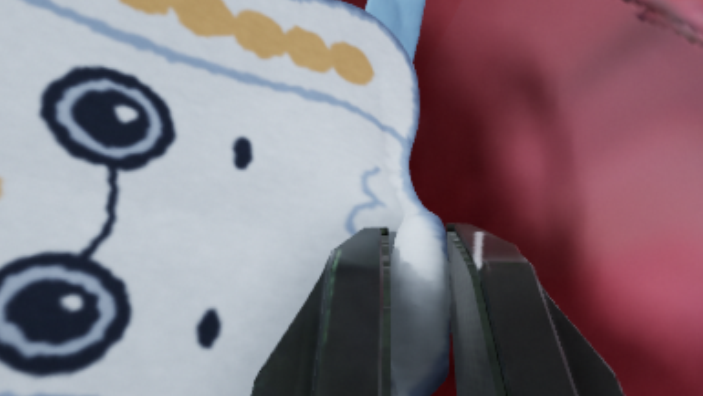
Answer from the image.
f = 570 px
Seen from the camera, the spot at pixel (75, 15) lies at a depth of 9.0 cm.
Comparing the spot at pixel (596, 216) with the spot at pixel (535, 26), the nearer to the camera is the spot at pixel (535, 26).
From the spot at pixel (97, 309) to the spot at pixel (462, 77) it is 21.7 cm.
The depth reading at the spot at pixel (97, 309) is 8.3 cm.
